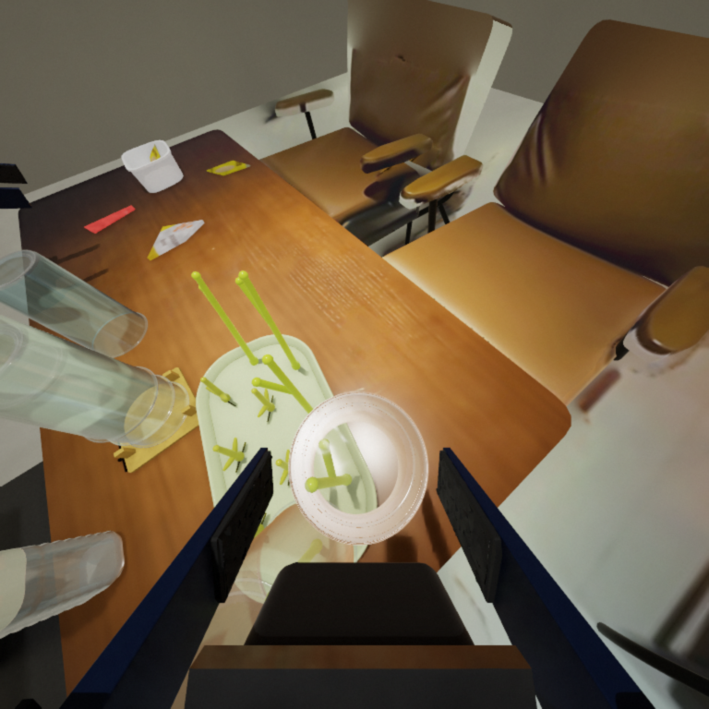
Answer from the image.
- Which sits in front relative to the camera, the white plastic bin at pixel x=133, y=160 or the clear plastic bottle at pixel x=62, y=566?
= clear plastic bottle
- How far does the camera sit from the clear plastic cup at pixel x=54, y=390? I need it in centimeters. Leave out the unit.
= 21.1
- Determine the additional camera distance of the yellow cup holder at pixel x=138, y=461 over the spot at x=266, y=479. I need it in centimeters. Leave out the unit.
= 20.2
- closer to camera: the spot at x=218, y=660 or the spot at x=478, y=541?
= spot at x=218, y=660
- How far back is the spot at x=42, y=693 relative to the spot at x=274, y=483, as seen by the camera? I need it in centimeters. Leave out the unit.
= 13.3
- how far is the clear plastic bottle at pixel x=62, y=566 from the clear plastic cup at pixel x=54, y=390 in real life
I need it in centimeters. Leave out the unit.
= 16.4
